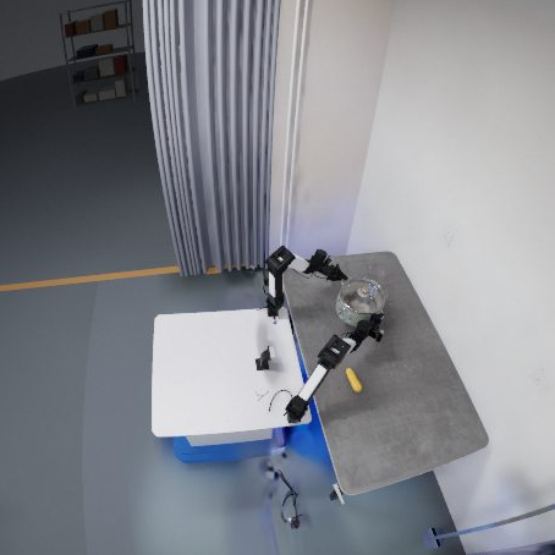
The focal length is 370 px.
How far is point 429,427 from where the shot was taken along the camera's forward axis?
5.030ft

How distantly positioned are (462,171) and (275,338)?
122.9cm

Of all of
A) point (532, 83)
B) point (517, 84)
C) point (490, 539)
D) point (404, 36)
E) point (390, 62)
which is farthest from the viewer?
point (390, 62)

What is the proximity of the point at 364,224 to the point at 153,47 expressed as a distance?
1.96m

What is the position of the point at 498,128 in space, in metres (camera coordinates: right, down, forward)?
(0.884, -0.591, 1.206)

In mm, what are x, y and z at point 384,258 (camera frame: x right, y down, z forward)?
(685, -118, 2290)

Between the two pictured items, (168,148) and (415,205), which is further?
(168,148)

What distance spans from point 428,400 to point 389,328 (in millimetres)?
461

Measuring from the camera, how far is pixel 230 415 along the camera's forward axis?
1.57 metres

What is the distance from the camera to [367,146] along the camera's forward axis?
2481 millimetres

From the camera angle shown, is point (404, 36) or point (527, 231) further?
point (404, 36)

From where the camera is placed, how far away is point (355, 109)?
2245mm

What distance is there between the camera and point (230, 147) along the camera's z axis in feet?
7.65

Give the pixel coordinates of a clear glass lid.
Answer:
(360, 294)

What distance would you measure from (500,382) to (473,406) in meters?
0.26

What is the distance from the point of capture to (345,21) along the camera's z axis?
69.98 inches

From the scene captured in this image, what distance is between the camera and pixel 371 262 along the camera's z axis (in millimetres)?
2264

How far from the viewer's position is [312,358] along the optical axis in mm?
1796
